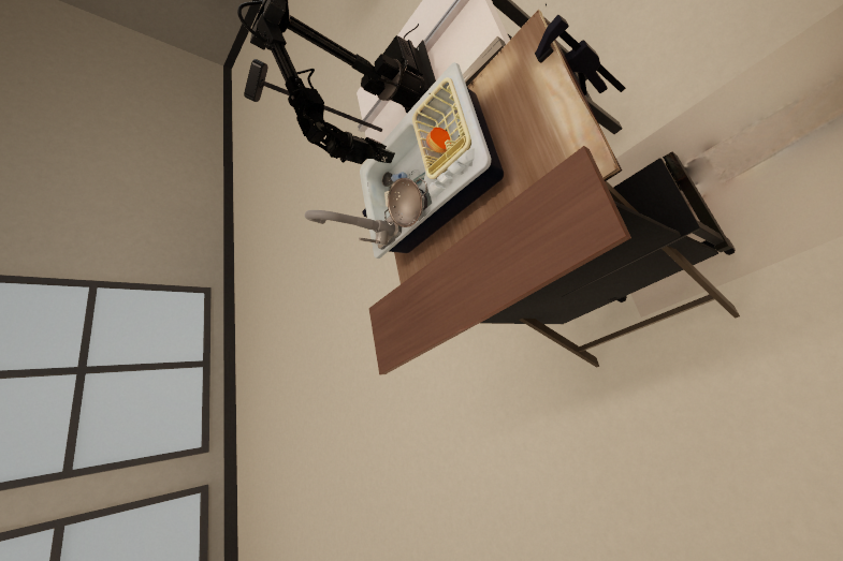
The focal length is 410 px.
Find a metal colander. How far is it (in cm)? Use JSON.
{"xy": [410, 209], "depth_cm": 88.1}
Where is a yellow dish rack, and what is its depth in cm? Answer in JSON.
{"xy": [451, 158], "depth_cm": 80.6}
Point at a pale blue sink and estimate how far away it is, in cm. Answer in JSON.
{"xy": [465, 190], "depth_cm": 80.8}
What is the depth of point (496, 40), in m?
0.927
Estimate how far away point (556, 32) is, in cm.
74.5
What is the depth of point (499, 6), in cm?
124.2
